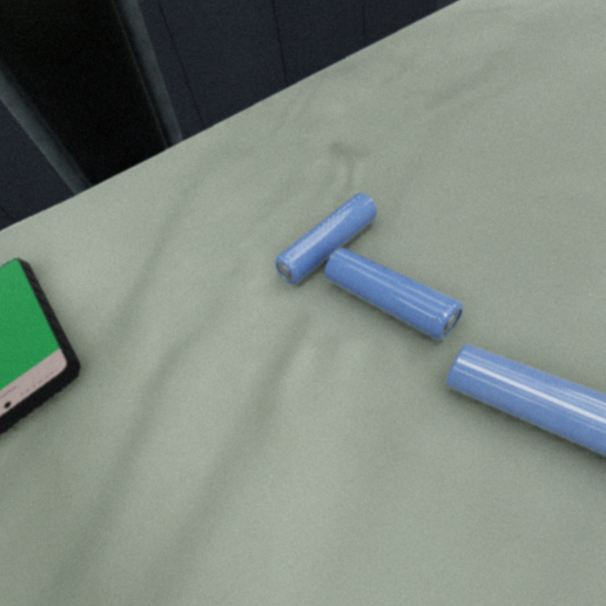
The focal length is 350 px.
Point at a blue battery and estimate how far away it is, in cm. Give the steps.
Position in the image: (554, 396)
Edge pixels: (568, 439), (587, 387)
Size in pixels = √((587 - 568)² + (439 - 387)²) = 55 px
Real size ≈ 1.7 cm
Distance = focal length × real size / size in pixels = 350 × 1.7 / 55 = 10.8 cm
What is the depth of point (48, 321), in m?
0.217
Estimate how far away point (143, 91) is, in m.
0.499
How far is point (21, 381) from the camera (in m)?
0.191
